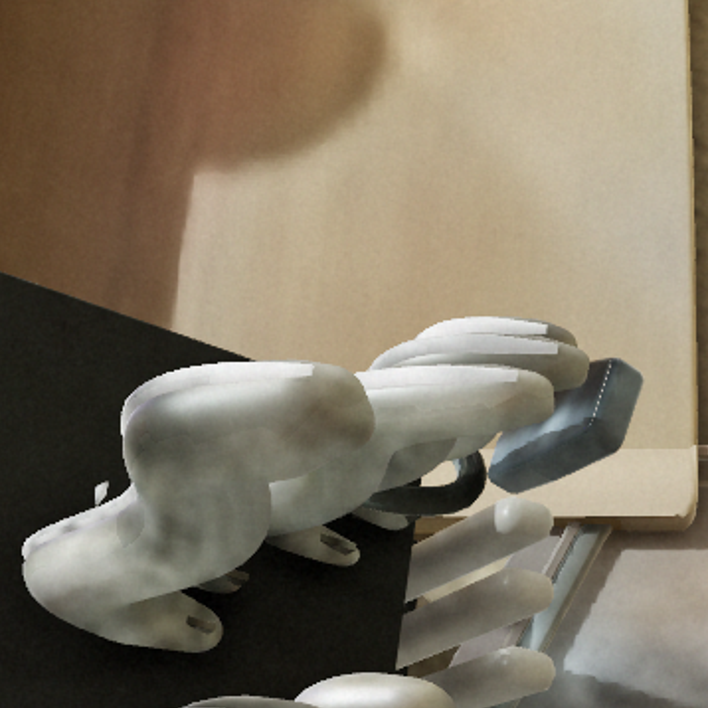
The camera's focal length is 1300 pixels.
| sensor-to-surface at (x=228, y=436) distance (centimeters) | 17.6 |
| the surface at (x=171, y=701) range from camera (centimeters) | 29.2 |
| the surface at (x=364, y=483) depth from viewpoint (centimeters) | 22.5 |
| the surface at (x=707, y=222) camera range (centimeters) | 52.7 |
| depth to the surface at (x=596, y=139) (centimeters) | 53.6 |
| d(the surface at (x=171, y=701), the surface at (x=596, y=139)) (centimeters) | 32.7 |
